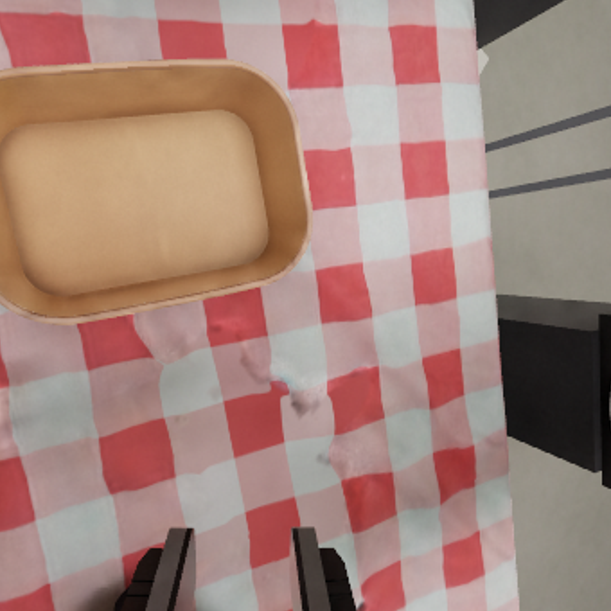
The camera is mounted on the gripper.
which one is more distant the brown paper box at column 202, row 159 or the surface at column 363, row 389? surface at column 363, row 389
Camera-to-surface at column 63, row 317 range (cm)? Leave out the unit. 19.0
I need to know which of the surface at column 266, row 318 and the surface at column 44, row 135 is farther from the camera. surface at column 266, row 318
